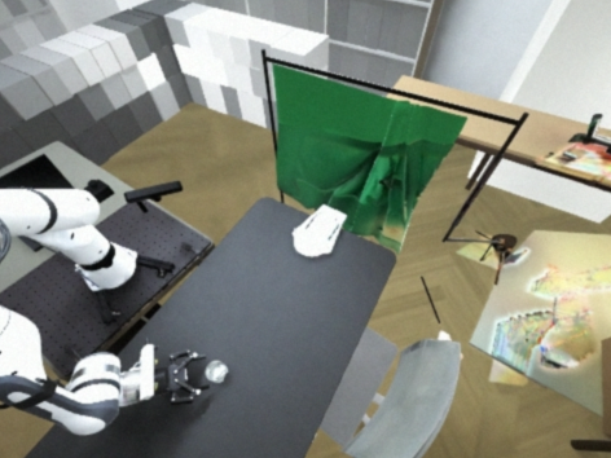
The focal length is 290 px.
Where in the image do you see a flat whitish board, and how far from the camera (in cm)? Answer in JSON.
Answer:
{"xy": [307, 234], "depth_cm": 122.7}

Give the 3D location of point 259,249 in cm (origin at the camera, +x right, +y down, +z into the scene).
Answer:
(-18.8, 9.0, 121.5)

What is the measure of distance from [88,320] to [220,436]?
24.31 inches

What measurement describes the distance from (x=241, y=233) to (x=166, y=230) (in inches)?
12.43

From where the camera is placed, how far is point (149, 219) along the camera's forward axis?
130.6cm

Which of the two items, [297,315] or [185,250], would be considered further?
[185,250]

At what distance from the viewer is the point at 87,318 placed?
102.9 cm

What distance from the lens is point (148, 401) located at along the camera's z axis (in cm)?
88.0

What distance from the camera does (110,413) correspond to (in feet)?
2.132

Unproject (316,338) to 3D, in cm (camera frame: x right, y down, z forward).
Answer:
(4.0, 38.3, 98.2)

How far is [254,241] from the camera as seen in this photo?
4.068ft

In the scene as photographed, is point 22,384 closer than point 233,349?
Yes

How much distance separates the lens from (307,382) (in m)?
0.897

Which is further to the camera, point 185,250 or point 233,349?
point 185,250

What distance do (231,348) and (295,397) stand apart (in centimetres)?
26.9

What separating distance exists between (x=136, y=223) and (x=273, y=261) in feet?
2.077

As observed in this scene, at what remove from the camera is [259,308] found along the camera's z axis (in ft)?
3.460

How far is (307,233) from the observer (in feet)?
4.038
